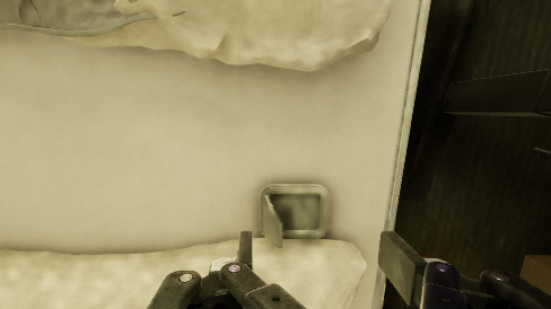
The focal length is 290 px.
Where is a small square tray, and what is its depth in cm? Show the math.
Pixel: (298, 210)
Endpoints: (259, 215), (328, 215)
Size in pixels = 328 - 259 = 69 px
Real size: about 5.1 cm
Depth = focal length * real size / size in pixels = 290 * 5.1 / 69 = 21.4 cm
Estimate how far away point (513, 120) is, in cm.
93.2
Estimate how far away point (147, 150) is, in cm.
21.2
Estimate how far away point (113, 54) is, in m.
0.194
